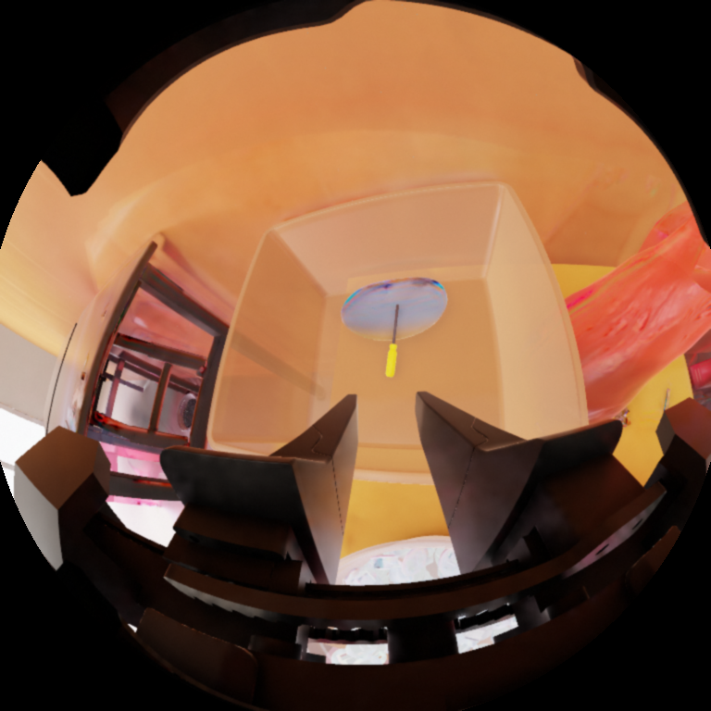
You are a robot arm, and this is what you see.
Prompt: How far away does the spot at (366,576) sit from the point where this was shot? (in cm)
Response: 17.9 cm from the camera.

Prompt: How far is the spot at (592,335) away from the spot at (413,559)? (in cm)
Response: Around 25.6 cm, point to point.

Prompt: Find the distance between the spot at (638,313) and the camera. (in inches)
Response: 4.2 in.

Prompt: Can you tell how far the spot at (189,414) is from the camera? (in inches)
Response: About 43.2 in.

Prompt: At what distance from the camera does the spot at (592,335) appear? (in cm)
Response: It's 15.1 cm away.

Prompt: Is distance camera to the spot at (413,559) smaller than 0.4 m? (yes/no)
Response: yes

